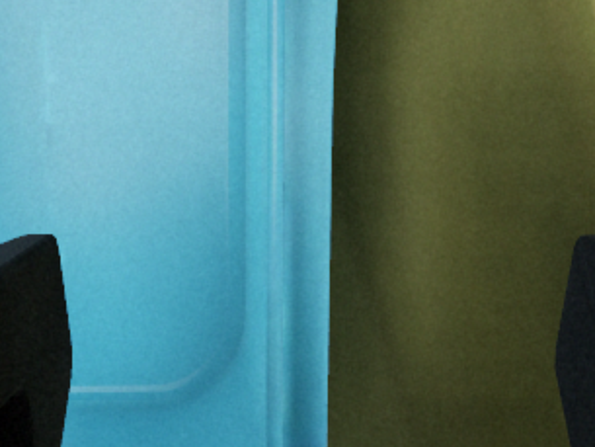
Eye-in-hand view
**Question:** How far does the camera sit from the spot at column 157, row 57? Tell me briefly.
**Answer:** About 15.9 centimetres.

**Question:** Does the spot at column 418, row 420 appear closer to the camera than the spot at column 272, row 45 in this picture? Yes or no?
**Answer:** no

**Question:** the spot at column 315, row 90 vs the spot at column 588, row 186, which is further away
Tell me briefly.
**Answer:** The spot at column 588, row 186 is deeper.

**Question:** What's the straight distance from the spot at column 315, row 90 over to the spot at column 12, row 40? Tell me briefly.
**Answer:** Close to 7.9 centimetres.

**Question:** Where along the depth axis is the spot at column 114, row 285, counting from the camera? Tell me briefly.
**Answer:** Close to 16.5 centimetres.

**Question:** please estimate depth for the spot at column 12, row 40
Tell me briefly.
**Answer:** I'd estimate 15.8 centimetres.

